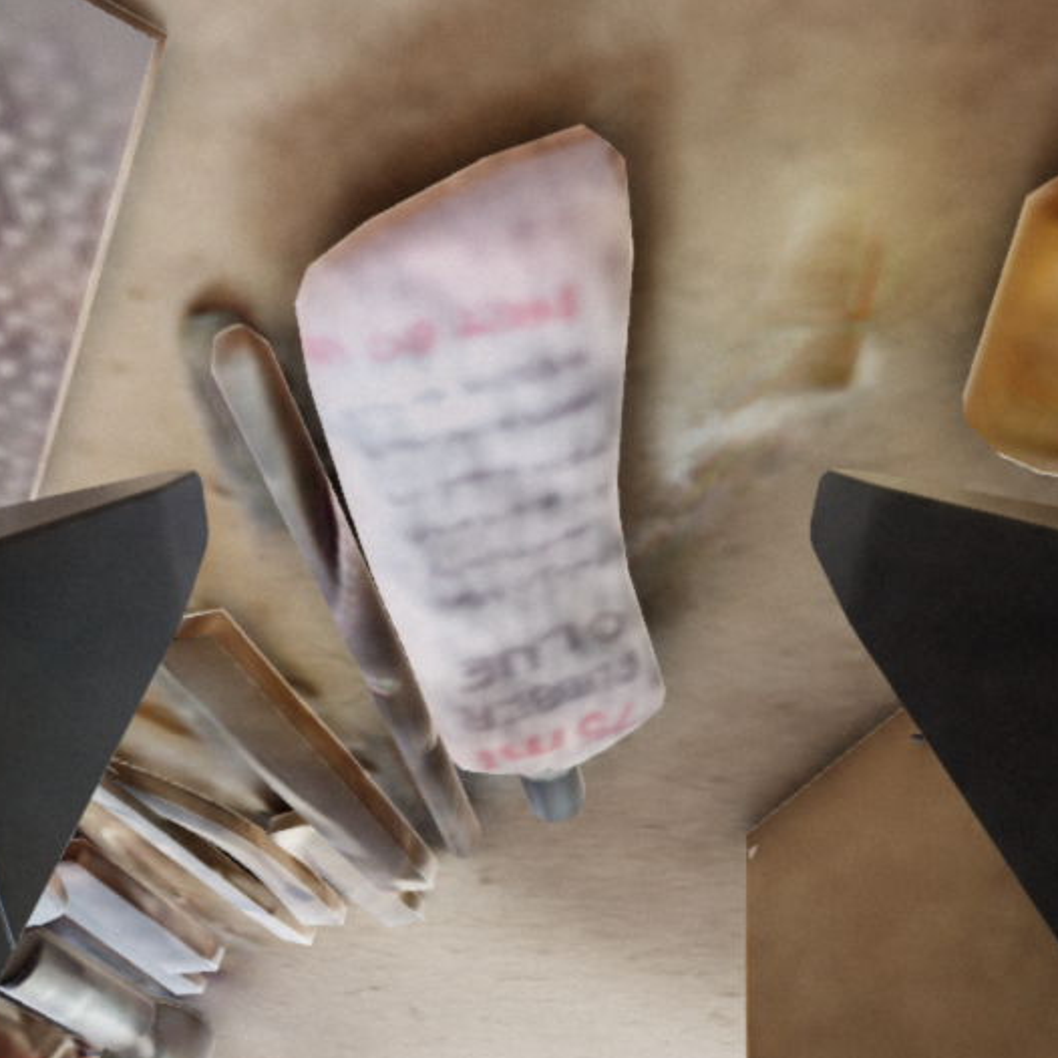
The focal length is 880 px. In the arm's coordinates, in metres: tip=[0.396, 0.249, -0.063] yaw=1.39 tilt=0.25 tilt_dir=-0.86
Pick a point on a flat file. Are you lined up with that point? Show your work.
Flat file: at (55, 105)
Going straight down, the gripper lands at: (530, 378)
Offset right in the picture ≈ -0.079 m
Offset up in the picture ≈ 0.032 m
Picture right, in the arm's axes = (cos(yaw), sin(yaw)) = (cos(1.39), sin(1.39)) = (0.180, 0.984)
Picture up, in the arm's axes = (-sin(yaw), cos(yaw)) = (-0.984, 0.180)
Move = offset right * picture right + offset up * picture up = -0.079 * (0.180, 0.984) + 0.032 * (-0.984, 0.180) = (-0.046, -0.072) m
New position = tip + move = (0.396, 0.249) + (-0.046, -0.072) = (0.350, 0.177) m
Length of the move = sqrt((-0.046)^2 + (-0.072)^2) = 0.085 m
Lined up (within 0.02 m)? 0.085 >= 0.02, so no
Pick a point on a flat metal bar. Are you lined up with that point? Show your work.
Flat metal bar: at (220, 869)
Going straight down, the gripper lands at: (530, 378)
Offset right in the picture ≈ -0.090 m
Offset up in the picture ≈ -0.203 m
Picture right, in the arm's axes = (cos(yaw), sin(yaw)) = (cos(1.39), sin(1.39)) = (0.180, 0.984)
Picture up, in the arm's axes = (-sin(yaw), cos(yaw)) = (-0.984, 0.180)
Move = offset right * picture right + offset up * picture up = -0.090 * (0.180, 0.984) + (-0.203) * (-0.984, 0.180) = (0.184, -0.125) m
New position = tip + move = (0.396, 0.249) + (0.184, -0.125) = (0.580, 0.124) m
Length of the move = sqrt(0.184^2 + (-0.125)^2) = 0.222 m
Lined up (within 0.02 m)? 0.222 >= 0.02, so no
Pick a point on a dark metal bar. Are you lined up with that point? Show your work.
Dark metal bar: at (244, 367)
Going straight down, the gripper lands at: (530, 378)
Offset right in the picture ≈ -0.051 m
Offset up in the picture ≈ -0.009 m
Picture right, in the arm's axes = (cos(yaw), sin(yaw)) = (cos(1.39), sin(1.39)) = (0.180, 0.984)
Picture up, in the arm's axes = (-sin(yaw), cos(yaw)) = (-0.984, 0.180)
Move = offset right * picture right + offset up * picture up = -0.051 * (0.180, 0.984) + (-0.009) * (-0.984, 0.180) = (0.000, -0.052) m
New position = tip + move = (0.396, 0.249) + (0.000, -0.052) = (0.396, 0.197) m
Length of the move = sqrt(0.000^2 + (-0.052)^2) = 0.052 m
Lined up (within 0.02 m)? 0.052 >= 0.02, so no
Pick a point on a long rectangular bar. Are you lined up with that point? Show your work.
Long rectangular bar: at (248, 709)
Going straight down, the gripper lands at: (530, 378)
Offset right in the picture ≈ -0.067 m
Offset up in the picture ≈ -0.115 m
Picture right, in the arm's axes = (cos(yaw), sin(yaw)) = (cos(1.39), sin(1.39)) = (0.180, 0.984)
Picture up, in the arm's axes = (-sin(yaw), cos(yaw)) = (-0.984, 0.180)
Move = offset right * picture right + offset up * picture up = -0.067 * (0.180, 0.984) + (-0.115) * (-0.984, 0.180) = (0.101, -0.087) m
New position = tip + move = (0.396, 0.249) + (0.101, -0.087) = (0.497, 0.162) m
Length of the move = sqrt(0.101^2 + (-0.087)^2) = 0.133 m
Lined up (within 0.02 m)? 0.133 >= 0.02, so no
